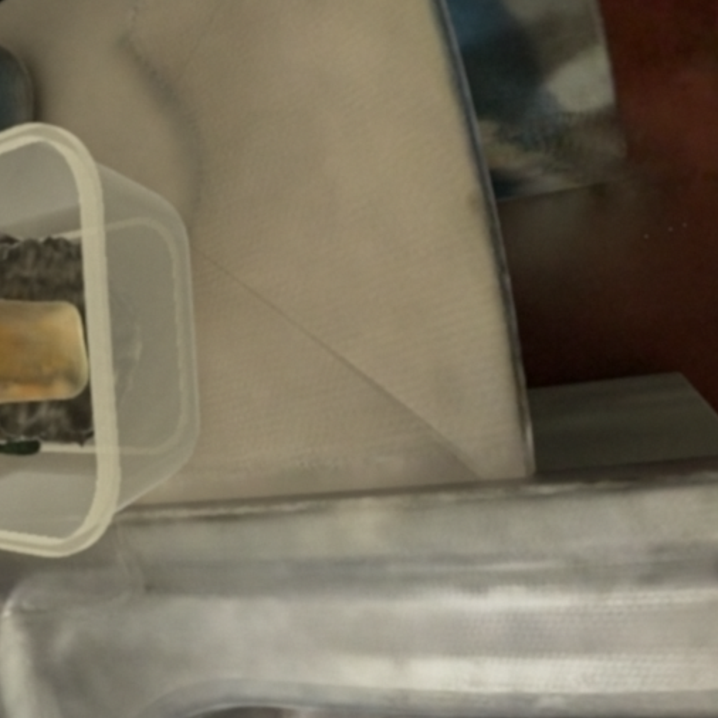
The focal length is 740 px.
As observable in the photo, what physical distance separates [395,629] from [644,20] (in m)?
0.98

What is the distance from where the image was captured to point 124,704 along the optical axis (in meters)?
0.28

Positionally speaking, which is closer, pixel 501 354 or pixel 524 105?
pixel 501 354

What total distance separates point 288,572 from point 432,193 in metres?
0.13

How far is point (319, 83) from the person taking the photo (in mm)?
246

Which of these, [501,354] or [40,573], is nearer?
[501,354]

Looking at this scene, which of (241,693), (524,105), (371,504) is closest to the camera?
(371,504)

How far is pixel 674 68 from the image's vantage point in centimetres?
92.6

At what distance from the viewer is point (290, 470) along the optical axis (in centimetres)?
25.7

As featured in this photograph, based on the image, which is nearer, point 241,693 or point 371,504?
point 371,504

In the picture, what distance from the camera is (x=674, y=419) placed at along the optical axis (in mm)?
444

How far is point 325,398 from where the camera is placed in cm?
25.1

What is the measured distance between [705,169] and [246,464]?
2.907ft

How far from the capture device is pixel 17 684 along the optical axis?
0.30m

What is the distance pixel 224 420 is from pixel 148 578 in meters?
0.07

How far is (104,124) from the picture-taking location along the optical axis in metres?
0.28

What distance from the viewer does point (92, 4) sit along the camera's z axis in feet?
0.93

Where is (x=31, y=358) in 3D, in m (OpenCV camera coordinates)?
(-0.091, -0.002, 0.195)

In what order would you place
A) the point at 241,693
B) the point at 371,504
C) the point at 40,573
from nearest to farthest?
the point at 371,504 → the point at 241,693 → the point at 40,573

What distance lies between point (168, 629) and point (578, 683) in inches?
6.20

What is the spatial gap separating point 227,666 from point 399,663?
0.07 meters

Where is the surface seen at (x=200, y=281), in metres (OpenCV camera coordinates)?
(-0.057, -0.029, 0.268)

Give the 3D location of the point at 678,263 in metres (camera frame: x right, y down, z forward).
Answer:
(0.432, -0.135, 0.943)
